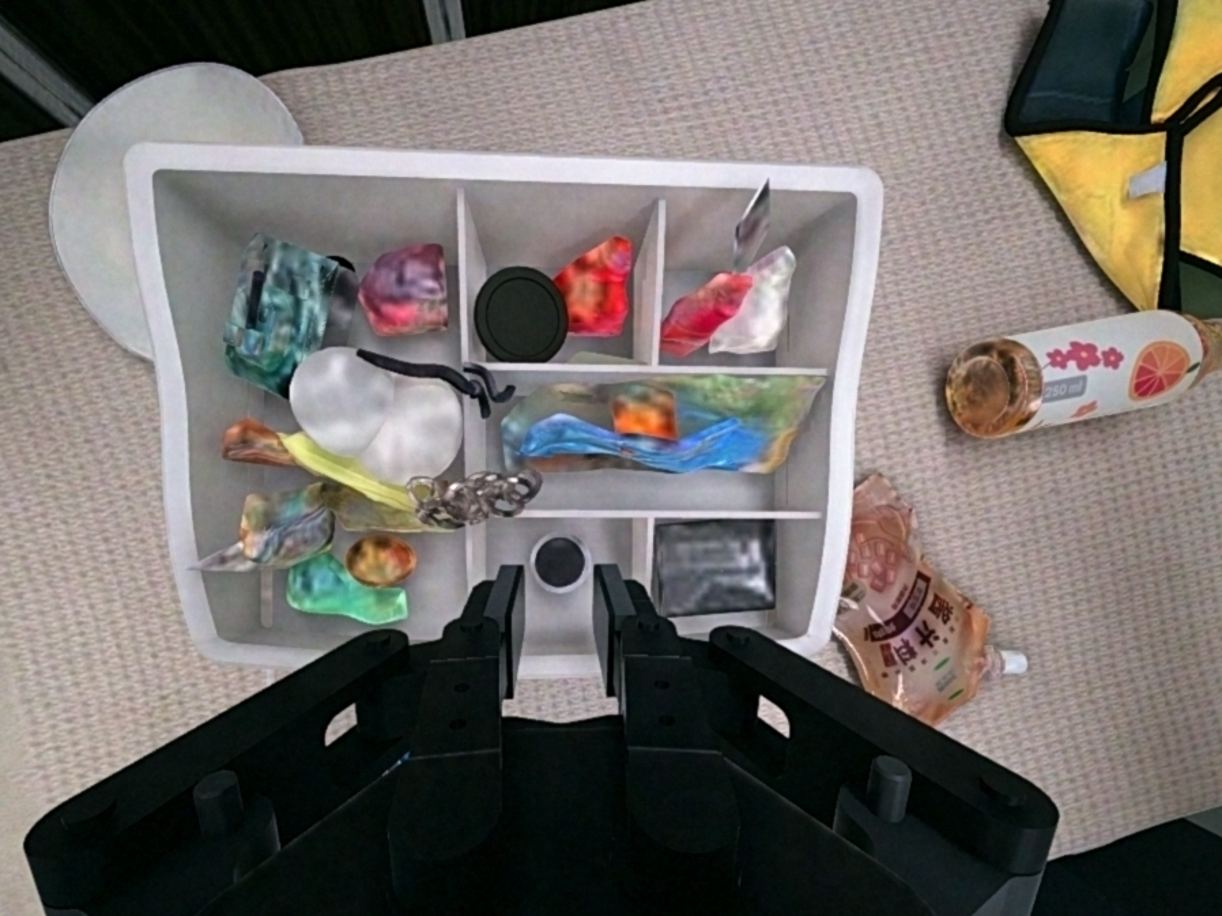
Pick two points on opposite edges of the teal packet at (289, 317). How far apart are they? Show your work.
True size ≈ 4.5 cm
Edges: (272, 391), (306, 250)
Size in pixels = √((306 - 272)² + (391 - 250)²) = 145 px
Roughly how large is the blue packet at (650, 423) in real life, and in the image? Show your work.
True size ≈ 10.3 cm
Edges: (500, 423), (804, 423)
Size in pixels = 804 - 500 = 304 px
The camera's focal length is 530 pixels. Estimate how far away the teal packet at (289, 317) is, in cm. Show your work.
Distance from the camera = focal length · true size / size in pixels = 530 · 4.5 / 145 = 16.4 cm
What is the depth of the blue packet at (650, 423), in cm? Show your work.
Distance from the camera = focal length · true size / size in pixels = 530 · 10.3 / 304 = 18.0 cm
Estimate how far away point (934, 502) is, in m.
0.402
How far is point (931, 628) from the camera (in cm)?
38.3
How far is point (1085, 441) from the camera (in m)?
0.408
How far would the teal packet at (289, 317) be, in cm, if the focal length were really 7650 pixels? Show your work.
Distance from the camera = focal length · true size / size in pixels = 7650 · 4.5 / 145 = 237.4 cm
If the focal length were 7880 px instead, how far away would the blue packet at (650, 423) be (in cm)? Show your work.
Distance from the camera = focal length · true size / size in pixels = 7880 · 10.3 / 304 = 267.0 cm
